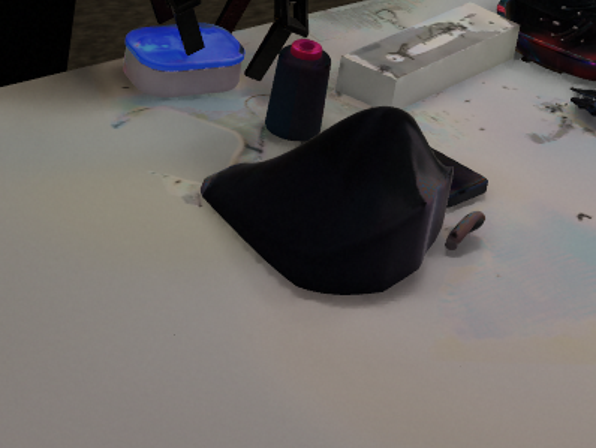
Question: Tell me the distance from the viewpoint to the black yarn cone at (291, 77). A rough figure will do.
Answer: Roughly 3.6 meters.

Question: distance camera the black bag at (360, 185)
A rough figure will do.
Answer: Roughly 3.4 meters.

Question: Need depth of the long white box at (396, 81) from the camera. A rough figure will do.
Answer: Roughly 3.7 meters.

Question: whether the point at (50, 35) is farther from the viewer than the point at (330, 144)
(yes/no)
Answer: Yes.

